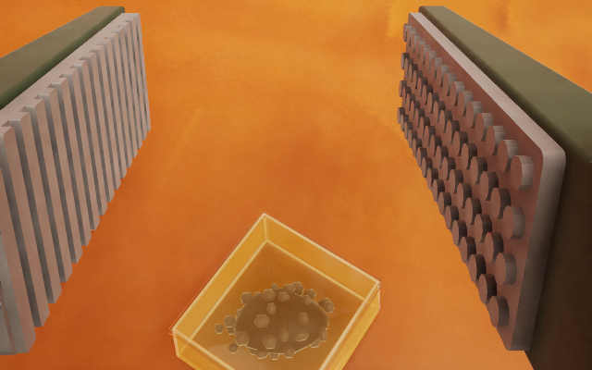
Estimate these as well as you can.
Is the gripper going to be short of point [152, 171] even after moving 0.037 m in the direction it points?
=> No.
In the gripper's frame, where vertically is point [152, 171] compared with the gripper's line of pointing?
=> Down by 0.030 m.
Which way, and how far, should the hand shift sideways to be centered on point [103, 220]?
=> Left by 0.039 m.
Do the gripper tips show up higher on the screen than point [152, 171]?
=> Yes.
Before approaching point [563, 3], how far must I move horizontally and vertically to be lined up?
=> Right by 0.080 m, then up by 0.001 m.
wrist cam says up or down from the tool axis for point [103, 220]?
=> Down.
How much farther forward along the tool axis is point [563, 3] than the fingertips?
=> 0.066 m.
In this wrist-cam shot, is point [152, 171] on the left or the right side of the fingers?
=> Left.
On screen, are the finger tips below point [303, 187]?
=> No.
